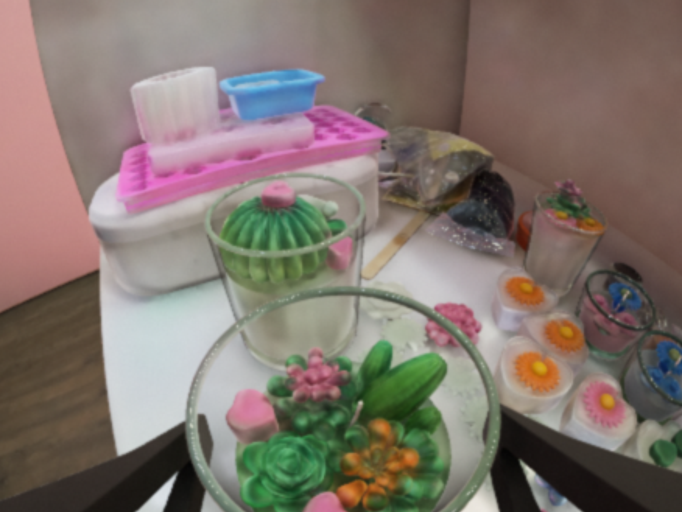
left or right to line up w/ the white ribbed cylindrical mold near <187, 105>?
Easy: left.
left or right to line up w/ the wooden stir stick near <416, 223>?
Easy: right.
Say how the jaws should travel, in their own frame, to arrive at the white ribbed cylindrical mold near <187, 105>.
The fingertips will meet the white ribbed cylindrical mold near <187, 105> after a gripper-frame move of 10.6 cm to the left, 11.7 cm up and 16.2 cm forward.
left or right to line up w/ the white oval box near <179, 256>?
Easy: left.
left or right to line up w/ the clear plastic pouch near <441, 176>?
Easy: right.
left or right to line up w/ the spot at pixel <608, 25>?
Easy: right.
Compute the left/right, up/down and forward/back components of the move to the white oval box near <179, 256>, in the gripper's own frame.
Move the gripper 11.4 cm to the left, 1.2 cm up and 14.9 cm forward.
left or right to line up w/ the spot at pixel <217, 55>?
Easy: left.
